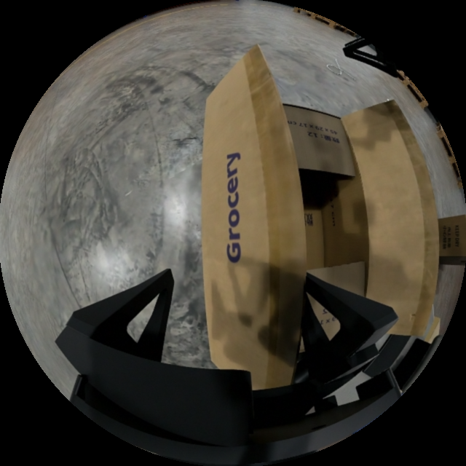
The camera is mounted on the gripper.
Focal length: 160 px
wrist-cam end effector alignment to pixel x=353, y=193:
245 millimeters right, then 35 millimeters up
the brown cardboard box at x=313, y=221 lateral offset from jaws:
215 millimeters right
wrist-cam vertical offset from the tool axis to pixel x=312, y=151:
100 millimeters up
pixel x=312, y=151 lateral offset from jaws:
143 millimeters right
gripper tip distance to pixel x=225, y=306:
69 millimeters
